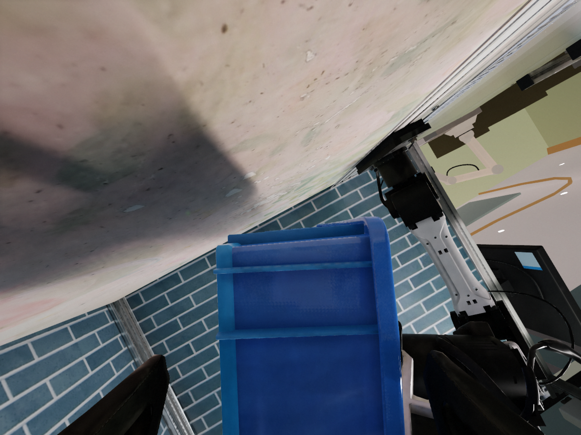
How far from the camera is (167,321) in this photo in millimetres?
747

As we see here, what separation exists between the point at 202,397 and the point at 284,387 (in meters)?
0.839

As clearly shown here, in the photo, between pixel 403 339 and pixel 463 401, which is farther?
pixel 403 339

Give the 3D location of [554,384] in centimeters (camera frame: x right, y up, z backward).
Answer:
(80.1, -50.8, -76.0)

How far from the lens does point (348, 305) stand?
0.089 metres

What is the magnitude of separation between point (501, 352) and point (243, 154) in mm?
269

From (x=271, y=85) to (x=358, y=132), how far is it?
0.648 feet

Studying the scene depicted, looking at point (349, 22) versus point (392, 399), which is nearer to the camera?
point (392, 399)

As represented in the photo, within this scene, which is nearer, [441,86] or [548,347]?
[548,347]

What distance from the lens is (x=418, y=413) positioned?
5.81 inches

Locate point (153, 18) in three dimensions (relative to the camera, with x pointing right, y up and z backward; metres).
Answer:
(-0.033, 0.048, -0.061)

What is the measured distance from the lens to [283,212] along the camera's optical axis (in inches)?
31.38

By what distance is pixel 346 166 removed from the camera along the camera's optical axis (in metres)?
0.514

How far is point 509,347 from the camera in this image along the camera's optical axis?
259 mm

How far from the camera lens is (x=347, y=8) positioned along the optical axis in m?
0.091

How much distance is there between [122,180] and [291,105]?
3.74 inches

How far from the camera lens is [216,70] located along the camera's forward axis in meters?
0.087
